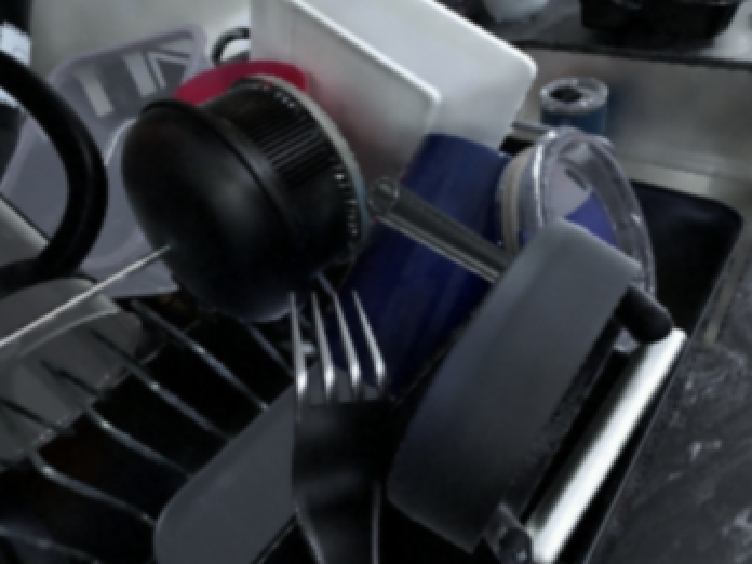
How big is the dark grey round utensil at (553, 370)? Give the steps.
Actual size ≈ 7.3 cm
Opposite edges: (451, 539), (624, 253)
Size in pixels = √((624 − 451)² + (539 − 253)²) = 334 px
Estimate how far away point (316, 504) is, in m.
0.13
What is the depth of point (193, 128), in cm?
19.3
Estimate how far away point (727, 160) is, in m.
0.74
